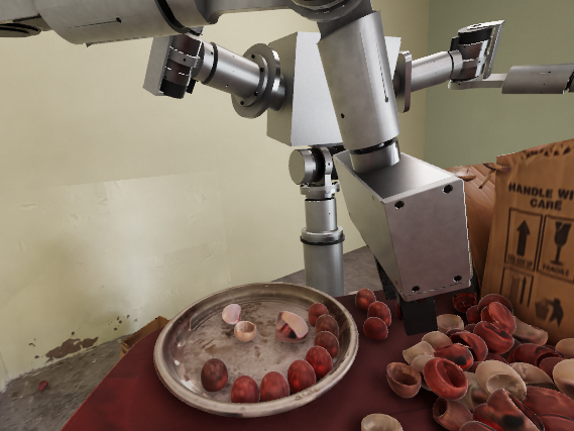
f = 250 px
Input: Does the red cup at 441,384 lie beyond 48 cm of the camera? Answer yes or no.
Output: no
Input: distance from the surface at 96,292 to the red cup at 441,384? Measure in cm. Just the number.
Output: 169.6
Input: does the surface at 96,292 sit closer to the lens than the surface at 16,187 does
Answer yes or no.
Output: no
Input: What is the distance between the camera and the surface at 551,368? Measure in cm. Just the number.
Output: 26.8
Input: Please determine whether the surface at 14,77 is closer to the camera than the surface at 122,305. Answer yes or no.
Output: yes
